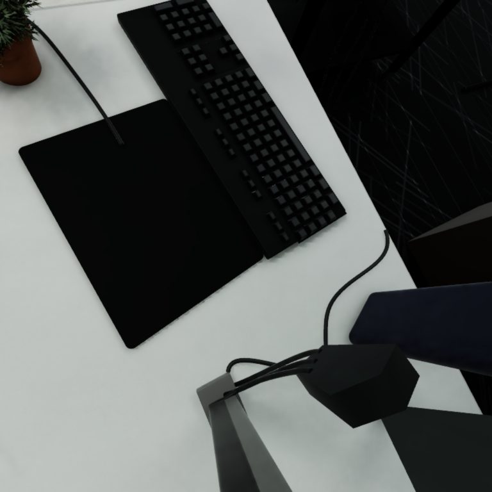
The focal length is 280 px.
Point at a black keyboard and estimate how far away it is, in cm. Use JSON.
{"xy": [220, 120], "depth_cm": 43.8}
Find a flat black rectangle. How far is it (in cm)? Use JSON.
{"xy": [162, 244], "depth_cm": 38.7}
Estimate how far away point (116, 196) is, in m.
0.388
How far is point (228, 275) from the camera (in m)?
0.397
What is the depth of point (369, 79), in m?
1.592
